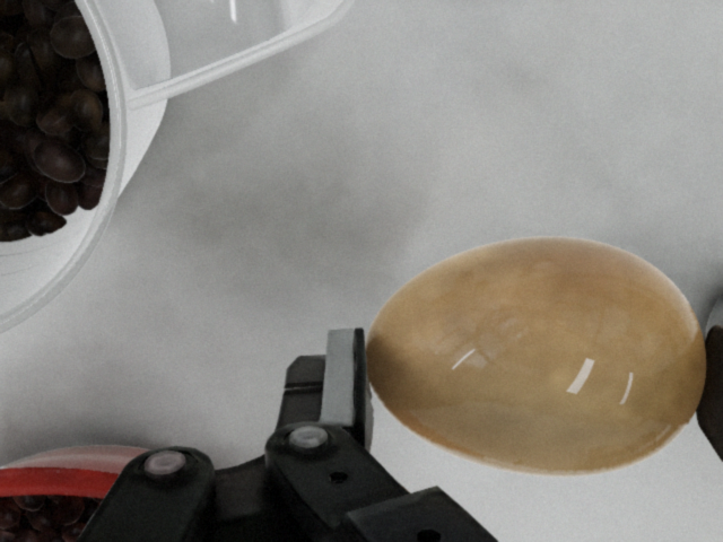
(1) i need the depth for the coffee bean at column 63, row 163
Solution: approx. 17 centimetres
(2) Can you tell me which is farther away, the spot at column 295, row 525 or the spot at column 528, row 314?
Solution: the spot at column 528, row 314
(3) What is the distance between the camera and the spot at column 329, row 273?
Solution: approx. 23 centimetres
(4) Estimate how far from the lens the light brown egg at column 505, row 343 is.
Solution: approx. 14 centimetres
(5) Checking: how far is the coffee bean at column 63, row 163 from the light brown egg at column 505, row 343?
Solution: approx. 9 centimetres
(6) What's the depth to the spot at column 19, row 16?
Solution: approx. 18 centimetres
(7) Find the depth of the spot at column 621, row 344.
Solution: approx. 14 centimetres
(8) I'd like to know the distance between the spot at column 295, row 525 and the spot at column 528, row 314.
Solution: approx. 5 centimetres
